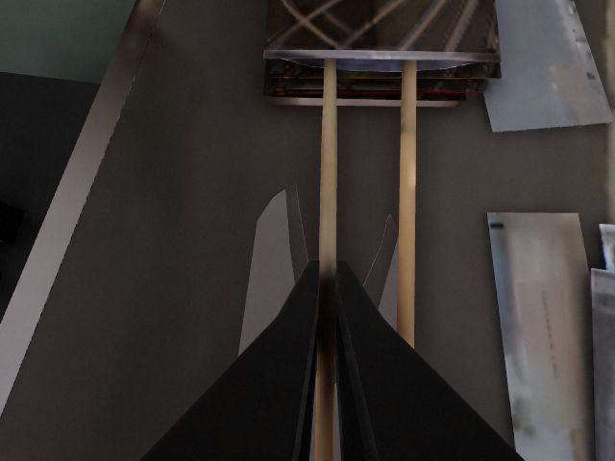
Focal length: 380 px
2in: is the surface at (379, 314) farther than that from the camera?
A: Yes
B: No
A
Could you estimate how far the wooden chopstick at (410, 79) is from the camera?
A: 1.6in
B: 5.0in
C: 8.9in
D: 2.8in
B
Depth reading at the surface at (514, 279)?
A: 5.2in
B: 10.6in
A
